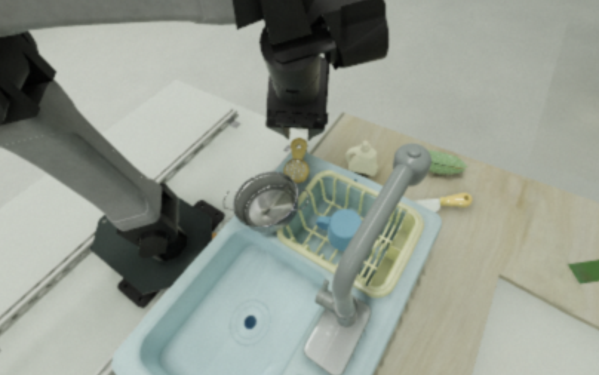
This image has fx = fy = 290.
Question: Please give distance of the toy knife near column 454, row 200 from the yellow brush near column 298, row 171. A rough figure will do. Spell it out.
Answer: twenty-nine centimetres

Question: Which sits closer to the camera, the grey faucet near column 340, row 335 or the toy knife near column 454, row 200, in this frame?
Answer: the grey faucet

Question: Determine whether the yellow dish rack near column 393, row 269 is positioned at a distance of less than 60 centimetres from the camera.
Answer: yes

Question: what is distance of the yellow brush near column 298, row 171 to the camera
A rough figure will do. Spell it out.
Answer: forty-six centimetres

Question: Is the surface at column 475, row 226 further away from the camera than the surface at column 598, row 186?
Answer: no

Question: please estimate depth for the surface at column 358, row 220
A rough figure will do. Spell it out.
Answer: forty-four centimetres

